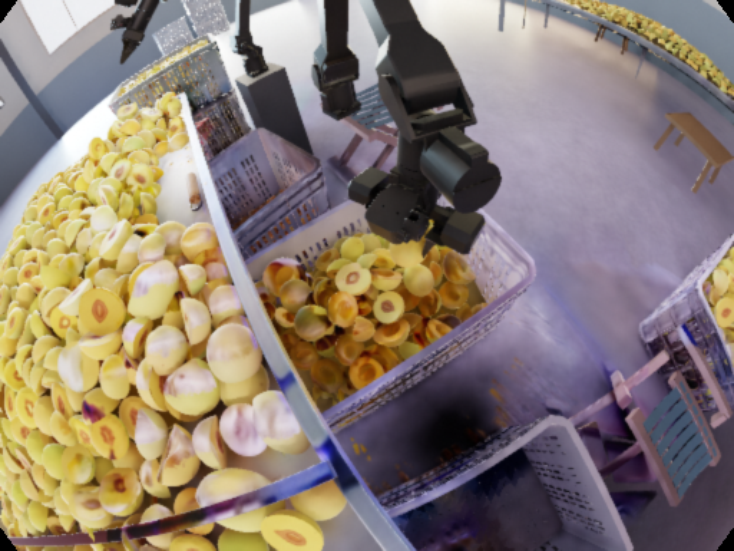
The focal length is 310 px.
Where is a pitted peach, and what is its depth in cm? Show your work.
Pixel: (337, 307)
Opposite edges: (329, 297), (354, 321)
Span in the image = √((354 − 329)² + (321 − 297)²) = 35 px
Physical span ≈ 6.2 cm
Depth = focal length × physical span / span in the image = 310 × 6.2 / 35 = 54.9 cm
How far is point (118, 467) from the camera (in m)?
0.25
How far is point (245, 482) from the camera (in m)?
0.24
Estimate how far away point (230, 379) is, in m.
0.30
